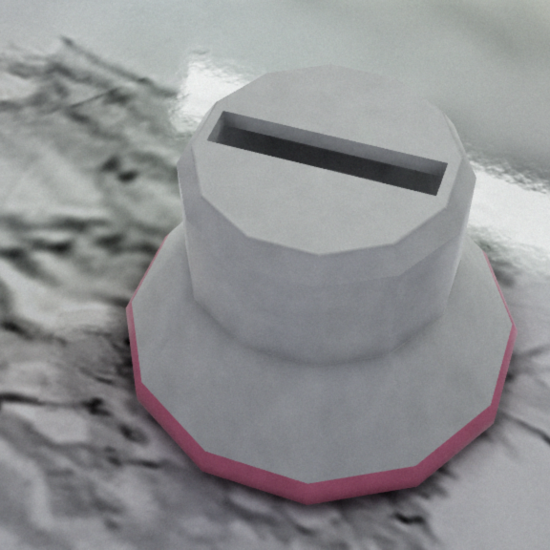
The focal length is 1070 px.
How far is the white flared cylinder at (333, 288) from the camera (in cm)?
16.9
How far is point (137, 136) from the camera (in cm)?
22.8
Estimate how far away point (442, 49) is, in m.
0.244
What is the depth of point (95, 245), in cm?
20.9
